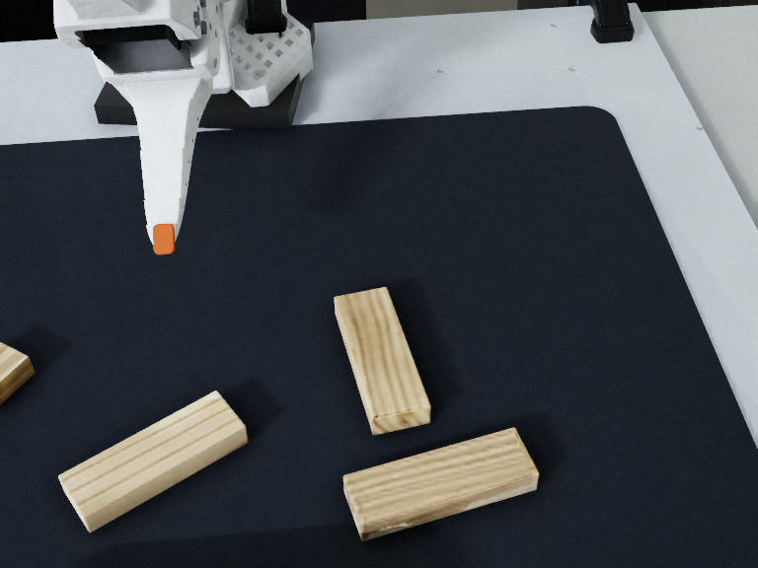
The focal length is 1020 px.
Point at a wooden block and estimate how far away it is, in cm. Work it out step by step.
Position in the image: (97, 495)
Edges: (72, 505), (234, 412)
Size in the image = √((234 - 72)² + (505 - 412)²) = 187 px
Physical size ≈ 6.4 cm
Depth = focal length × physical size / size in the image = 1020 × 6.4 / 187 = 34.9 cm
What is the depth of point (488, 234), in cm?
45.2
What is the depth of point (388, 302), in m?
0.409
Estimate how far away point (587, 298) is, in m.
0.422
